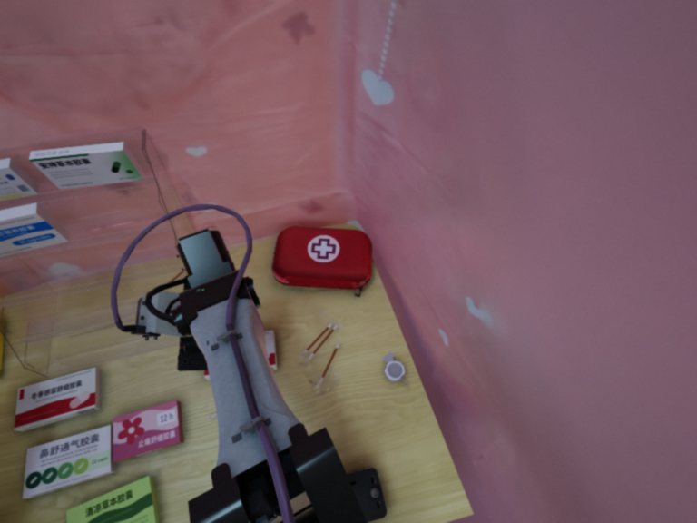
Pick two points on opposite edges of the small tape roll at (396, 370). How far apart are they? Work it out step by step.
Real size ≈ 5.4 cm
Opposite edges: (389, 351), (397, 381)
Size in pixels = sqrt((397 - 389)^2 + (381 - 351)^2) = 31 px
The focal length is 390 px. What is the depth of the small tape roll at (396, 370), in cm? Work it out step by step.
Distance = focal length * real size / size in pixels = 390 * 5.4 / 31 = 67.9 cm
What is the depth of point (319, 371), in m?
0.724
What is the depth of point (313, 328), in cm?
76.6
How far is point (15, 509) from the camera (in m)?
0.605
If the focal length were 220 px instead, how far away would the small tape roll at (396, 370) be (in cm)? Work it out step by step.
Distance = focal length * real size / size in pixels = 220 * 5.4 / 31 = 38.3 cm
